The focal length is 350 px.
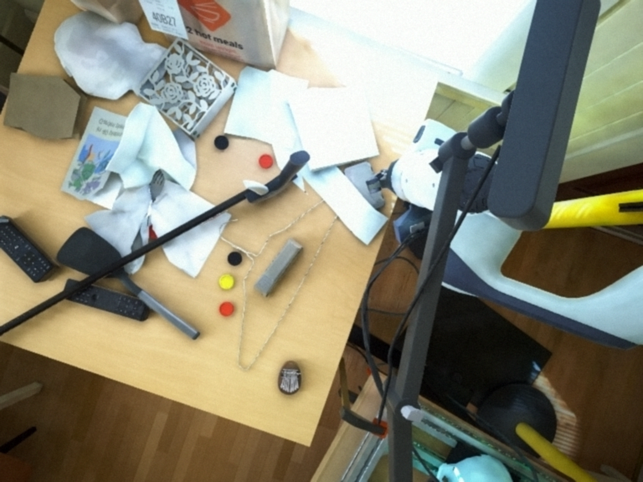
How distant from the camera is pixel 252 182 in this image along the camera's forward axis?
2.200 feet

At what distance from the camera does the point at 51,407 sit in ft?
4.899

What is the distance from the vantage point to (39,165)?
30.72 inches

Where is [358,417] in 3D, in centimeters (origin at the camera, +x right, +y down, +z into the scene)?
(7.3, 34.5, 68.2)

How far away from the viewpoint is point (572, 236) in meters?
1.576

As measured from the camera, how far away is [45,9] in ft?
2.584

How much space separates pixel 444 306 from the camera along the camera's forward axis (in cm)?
154.9

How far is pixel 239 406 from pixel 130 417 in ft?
3.402

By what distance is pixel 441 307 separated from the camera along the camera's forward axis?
1.548 m

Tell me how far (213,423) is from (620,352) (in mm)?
1836

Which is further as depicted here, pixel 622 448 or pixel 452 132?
pixel 622 448

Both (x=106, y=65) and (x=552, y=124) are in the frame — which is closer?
(x=552, y=124)

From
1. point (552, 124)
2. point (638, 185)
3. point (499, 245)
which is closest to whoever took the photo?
point (552, 124)

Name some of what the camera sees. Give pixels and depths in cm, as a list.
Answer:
- napkin holder [172, 62]: 75.8 cm
- flat brown polygon [38, 112]: 76.0 cm
- remote control [23, 241]: 74.9 cm
- crumpled bag [106, 49]: 72.4 cm

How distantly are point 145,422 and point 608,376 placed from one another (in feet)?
6.725

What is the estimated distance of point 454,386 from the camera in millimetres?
1400

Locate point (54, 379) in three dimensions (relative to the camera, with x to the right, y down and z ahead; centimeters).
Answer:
(-114.0, 59.2, 149.6)

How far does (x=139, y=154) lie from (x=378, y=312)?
1.131 meters
